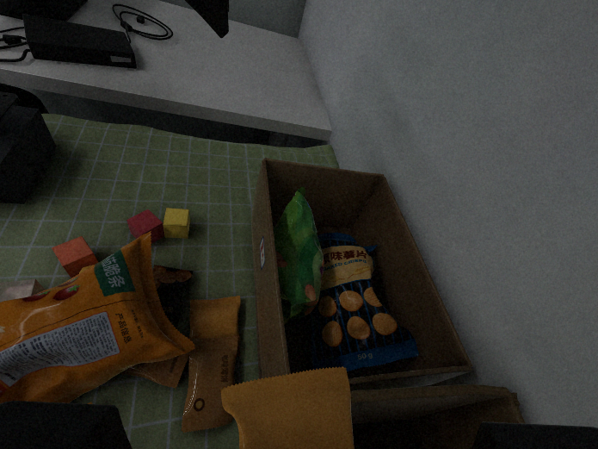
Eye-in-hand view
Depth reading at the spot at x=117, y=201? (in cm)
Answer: 49.2
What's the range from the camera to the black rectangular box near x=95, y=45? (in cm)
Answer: 65.8
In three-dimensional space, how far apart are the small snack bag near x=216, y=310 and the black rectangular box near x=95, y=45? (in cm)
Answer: 67.1
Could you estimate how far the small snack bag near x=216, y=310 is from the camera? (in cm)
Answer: 40.8
